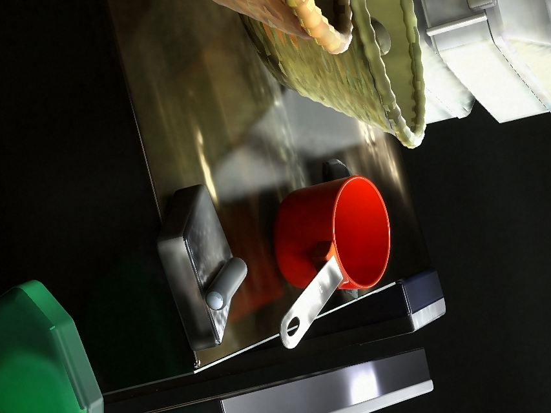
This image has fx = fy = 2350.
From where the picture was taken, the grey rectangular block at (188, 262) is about 0.992m away.
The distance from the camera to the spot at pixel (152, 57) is 1.053m.
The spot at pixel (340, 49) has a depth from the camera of 1.087m.
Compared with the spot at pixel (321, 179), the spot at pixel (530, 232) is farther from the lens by 0.288m.
